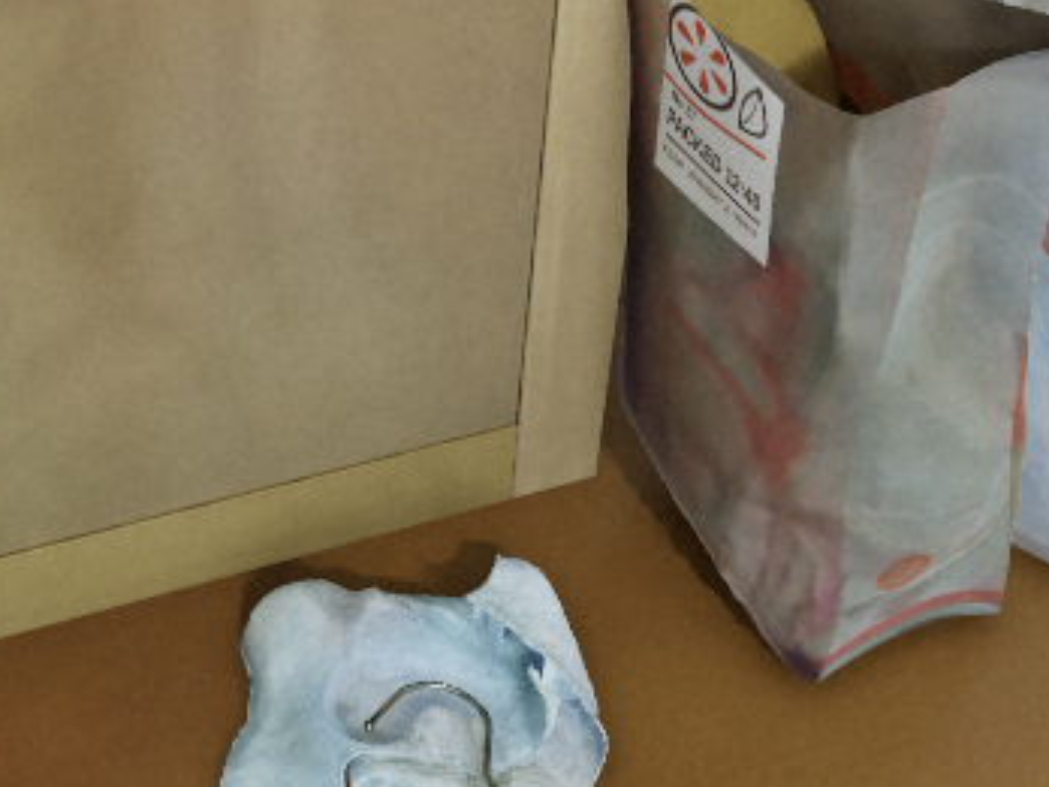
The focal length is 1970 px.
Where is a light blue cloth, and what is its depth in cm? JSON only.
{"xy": [311, 664], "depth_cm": 76.5}
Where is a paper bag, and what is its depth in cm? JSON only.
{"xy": [755, 345], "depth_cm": 73.7}
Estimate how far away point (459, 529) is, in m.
0.859
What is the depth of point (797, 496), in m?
0.761
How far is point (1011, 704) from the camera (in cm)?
82.4
